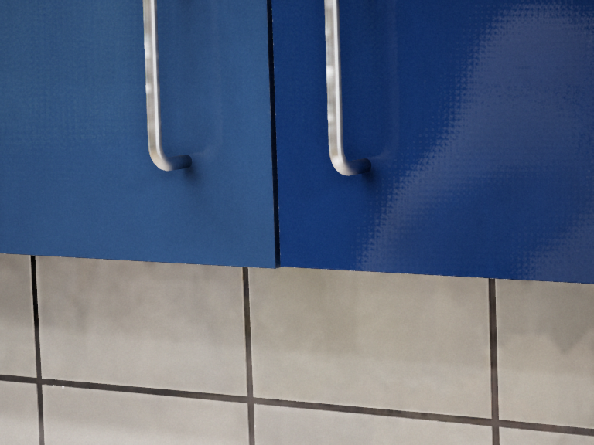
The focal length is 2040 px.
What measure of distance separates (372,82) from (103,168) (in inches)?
6.77

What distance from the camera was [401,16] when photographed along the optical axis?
967 mm

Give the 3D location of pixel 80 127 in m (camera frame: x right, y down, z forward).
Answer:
(-0.115, -0.051, 1.081)

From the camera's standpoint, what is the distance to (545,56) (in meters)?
0.929

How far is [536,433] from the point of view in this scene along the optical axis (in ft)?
4.526

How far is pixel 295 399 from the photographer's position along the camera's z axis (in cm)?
148.4

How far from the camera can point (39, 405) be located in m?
1.618

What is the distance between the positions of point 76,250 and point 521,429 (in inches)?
16.49

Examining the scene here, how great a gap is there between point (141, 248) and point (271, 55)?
131 mm

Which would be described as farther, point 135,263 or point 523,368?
point 135,263

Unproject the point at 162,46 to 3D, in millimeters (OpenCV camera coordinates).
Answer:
(-69, -90, 1045)

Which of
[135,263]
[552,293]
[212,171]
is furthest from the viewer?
[135,263]

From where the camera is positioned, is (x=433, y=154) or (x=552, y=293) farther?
(x=552, y=293)

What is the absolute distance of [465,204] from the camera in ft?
3.150

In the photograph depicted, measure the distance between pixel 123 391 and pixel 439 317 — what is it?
28.9cm

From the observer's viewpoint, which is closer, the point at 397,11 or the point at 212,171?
the point at 397,11

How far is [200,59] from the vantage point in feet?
3.388

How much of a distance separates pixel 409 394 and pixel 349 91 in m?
0.482

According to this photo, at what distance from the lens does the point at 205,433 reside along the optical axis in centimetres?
153.1

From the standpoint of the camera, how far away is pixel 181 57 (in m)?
1.039

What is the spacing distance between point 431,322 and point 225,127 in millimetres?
423

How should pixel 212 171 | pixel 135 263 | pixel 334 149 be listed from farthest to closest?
pixel 135 263 > pixel 212 171 > pixel 334 149

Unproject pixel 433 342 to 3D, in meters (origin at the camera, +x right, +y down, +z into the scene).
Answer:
(0.095, 0.083, 1.415)
